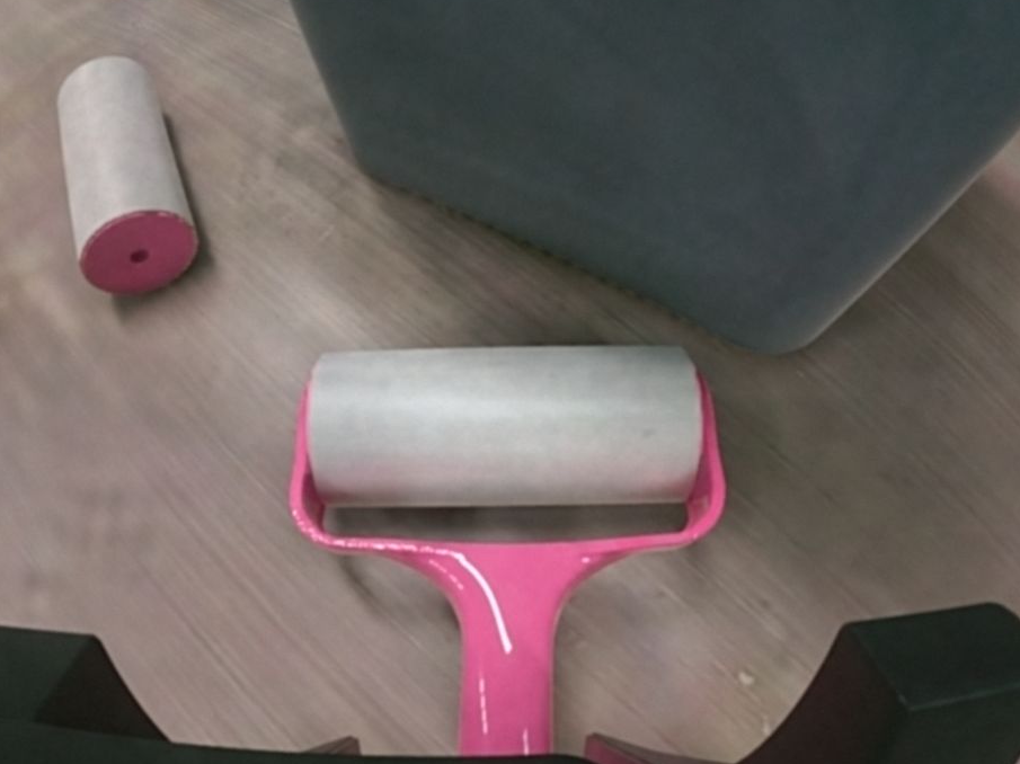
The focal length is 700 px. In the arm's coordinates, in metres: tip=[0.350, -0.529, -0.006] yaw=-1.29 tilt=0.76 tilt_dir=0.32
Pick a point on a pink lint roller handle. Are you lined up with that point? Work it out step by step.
Pink lint roller handle: at (519, 580)
Where the gripper would land if lowered vertically: (477, 736)
Gap right in the image ≈ 0.011 m
Gap up in the image ≈ 0.039 m
Image right, in the arm's axes = (cos(yaw), sin(yaw)) = (cos(-1.29), sin(-1.29)) = (0.277, -0.961)
Image up, in the arm's axes = (-sin(yaw), cos(yaw)) = (0.961, 0.277)
Move = gap right · image right + gap up · image up = 0.011 · (0.277, -0.961) + 0.039 · (0.961, 0.277) = (0.041, 0.000) m
Goal = tip + move = (0.350, -0.529) + (0.041, 0.000) = (0.391, -0.529) m
Distance to move = √(0.041² + 0.000²) = 0.041 m
Lined up (within 0.02 m)? 0.041 ≥ 0.02, so no
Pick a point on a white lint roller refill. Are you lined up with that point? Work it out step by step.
White lint roller refill: at (117, 175)
Where the gripper would land if lowered vertically: (477, 736)
Gap right in the image ≈ -0.115 m
Gap up in the image ≈ 0.173 m
Image right, in the arm's axes = (cos(yaw), sin(yaw)) = (cos(-1.29), sin(-1.29)) = (0.277, -0.961)
Image up, in the arm's axes = (-sin(yaw), cos(yaw)) = (0.961, 0.277)
Move = gap right · image right + gap up · image up = -0.115 · (0.277, -0.961) + 0.173 · (0.961, 0.277) = (0.134, 0.158) m
Goal = tip + move = (0.350, -0.529) + (0.134, 0.158) = (0.484, -0.371) m
Distance to move = √(0.134² + 0.158²) = 0.207 m
Lined up (within 0.02 m)? 0.207 ≥ 0.02, so no
